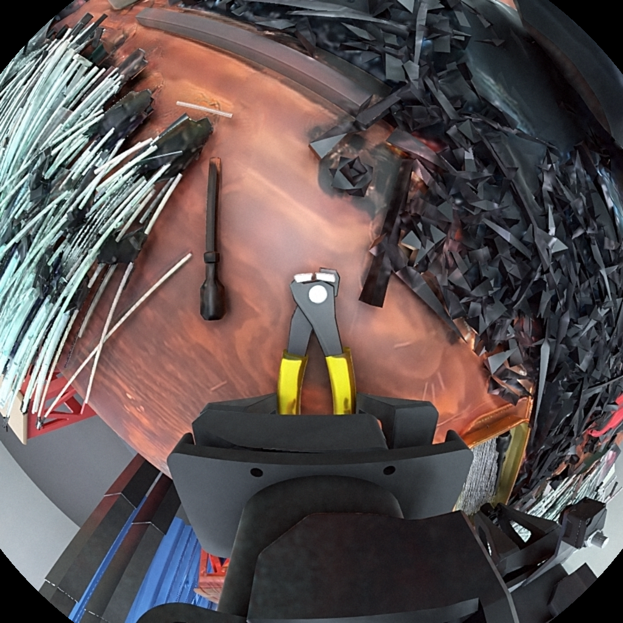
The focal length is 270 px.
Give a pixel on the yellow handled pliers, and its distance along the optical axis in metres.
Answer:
[318,299], 0.151 metres

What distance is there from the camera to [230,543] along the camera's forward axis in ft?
0.252

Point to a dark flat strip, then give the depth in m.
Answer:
(329, 79), 0.124 m

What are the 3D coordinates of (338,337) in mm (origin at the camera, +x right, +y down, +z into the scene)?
(16, 15, 156)

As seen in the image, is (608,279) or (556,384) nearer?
(608,279)

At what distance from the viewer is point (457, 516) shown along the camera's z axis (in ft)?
0.155

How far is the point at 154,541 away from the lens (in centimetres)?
35.3

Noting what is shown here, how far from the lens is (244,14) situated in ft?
0.387

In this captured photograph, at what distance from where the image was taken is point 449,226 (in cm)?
13.9

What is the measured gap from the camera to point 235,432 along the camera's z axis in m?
0.087

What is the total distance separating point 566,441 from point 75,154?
1.665ft

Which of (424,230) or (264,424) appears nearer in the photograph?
(264,424)

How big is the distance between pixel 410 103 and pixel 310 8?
0.338 ft

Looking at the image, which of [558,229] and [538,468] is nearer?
[558,229]

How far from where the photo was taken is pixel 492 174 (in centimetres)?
12.4

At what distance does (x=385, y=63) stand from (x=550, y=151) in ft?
0.456

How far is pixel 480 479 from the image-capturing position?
188 millimetres

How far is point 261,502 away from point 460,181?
0.567 feet

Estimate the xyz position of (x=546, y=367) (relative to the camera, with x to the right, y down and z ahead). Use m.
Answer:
(0.182, 0.043, 0.150)
